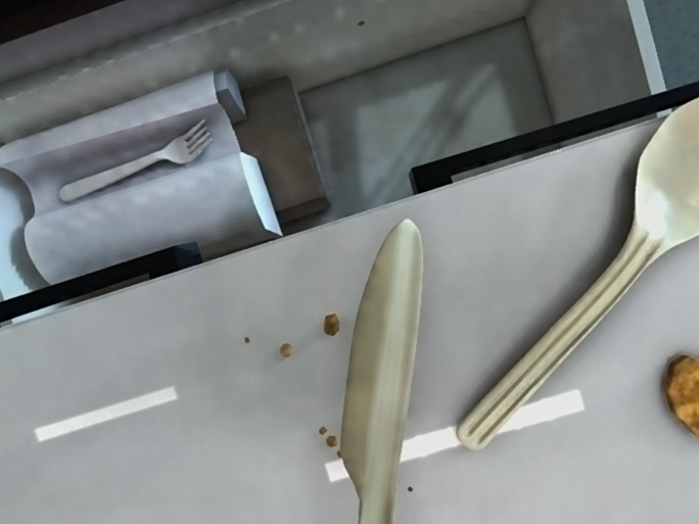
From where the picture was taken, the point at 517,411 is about 15.0cm away.
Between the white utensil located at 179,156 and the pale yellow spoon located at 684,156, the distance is 44.3cm.
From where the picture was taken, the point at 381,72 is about 59.9cm away.
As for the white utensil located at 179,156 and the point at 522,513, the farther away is the white utensil located at 179,156.
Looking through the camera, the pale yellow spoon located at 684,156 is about 14.5cm away.
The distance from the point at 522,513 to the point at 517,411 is 3.8cm.
